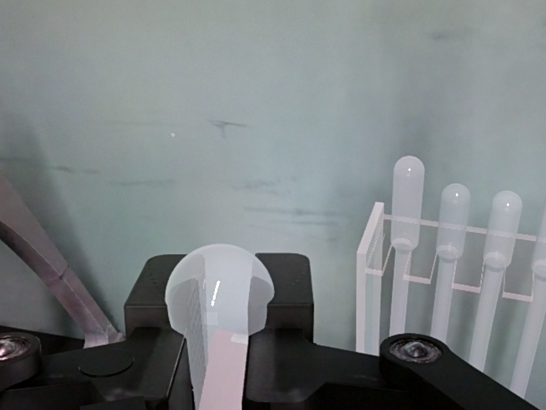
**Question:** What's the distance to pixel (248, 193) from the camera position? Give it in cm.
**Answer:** 39

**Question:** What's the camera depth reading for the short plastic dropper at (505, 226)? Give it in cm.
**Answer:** 29

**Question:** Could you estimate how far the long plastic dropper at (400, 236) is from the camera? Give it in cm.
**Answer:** 31

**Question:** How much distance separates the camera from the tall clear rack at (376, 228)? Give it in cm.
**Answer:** 33

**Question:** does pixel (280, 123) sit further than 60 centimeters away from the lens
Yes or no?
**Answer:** no

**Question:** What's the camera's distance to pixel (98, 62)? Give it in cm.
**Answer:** 36

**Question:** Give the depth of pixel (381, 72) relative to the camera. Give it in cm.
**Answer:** 32

